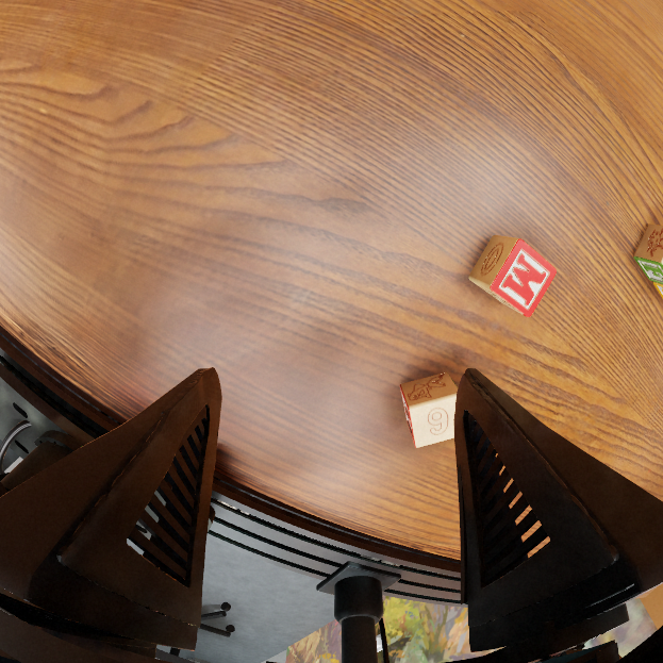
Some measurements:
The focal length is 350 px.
The distance from the camera to the alphabet block at pixel (515,261) is 14.9 cm.
When the spot at (433,441) and the spot at (655,408) are compared by camera distance, the farther is the spot at (655,408).
Along the optical axis, the spot at (405,633) is offset behind the spot at (627,384) by 82.1 cm.
From the viewpoint of this photo, the spot at (367,236) is 17.6 cm away.
The spot at (434,462) appears at a camera distance of 22.2 cm.
The spot at (631,212) sits 16.4 cm from the camera.
